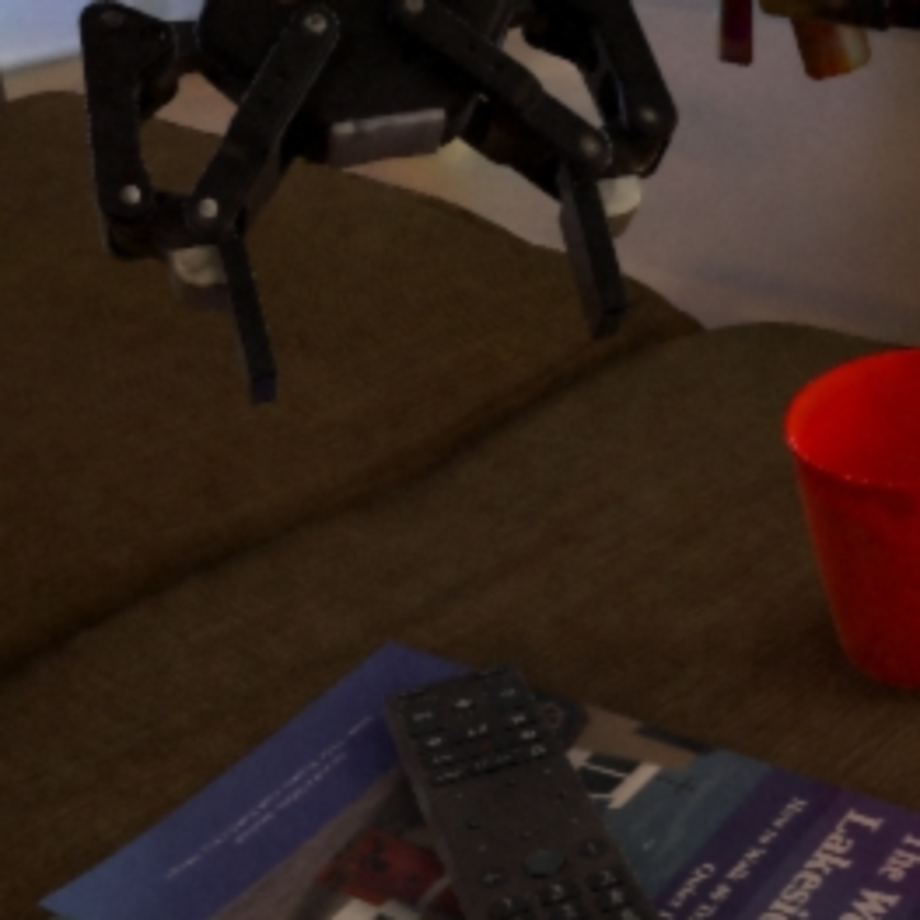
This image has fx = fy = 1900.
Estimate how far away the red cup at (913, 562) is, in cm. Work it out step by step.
Actual size ≈ 10.5 cm
Edges: (913, 349), (913, 689)
Size in the image = 689 - 349 = 340 px
Distance from the camera = focal length * actual size / size in the image = 1900 * 10.5 / 340 = 58.7 cm
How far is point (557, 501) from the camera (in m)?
0.715
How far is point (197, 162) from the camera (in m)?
1.059
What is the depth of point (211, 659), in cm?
65.6
